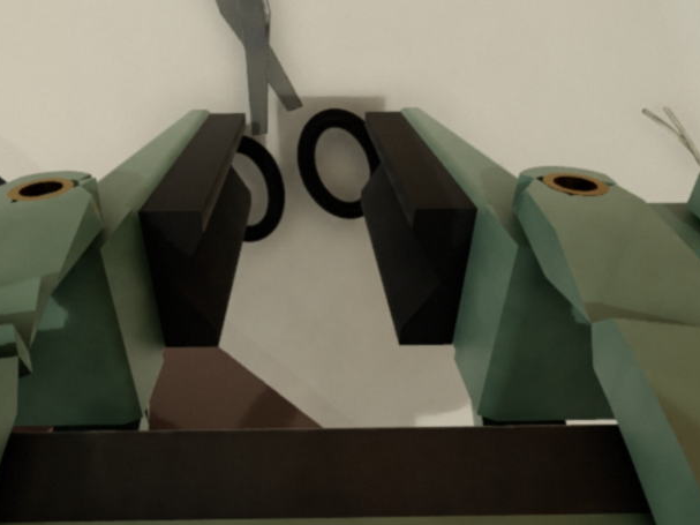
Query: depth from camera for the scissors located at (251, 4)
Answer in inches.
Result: 4.0 in
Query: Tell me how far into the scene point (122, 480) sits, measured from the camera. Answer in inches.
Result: 0.9 in
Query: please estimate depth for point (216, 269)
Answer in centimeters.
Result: 7.1 cm
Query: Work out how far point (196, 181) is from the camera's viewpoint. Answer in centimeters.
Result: 6.1 cm
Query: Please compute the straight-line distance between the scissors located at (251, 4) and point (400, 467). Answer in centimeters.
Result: 10.8 cm
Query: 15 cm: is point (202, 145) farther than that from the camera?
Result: no
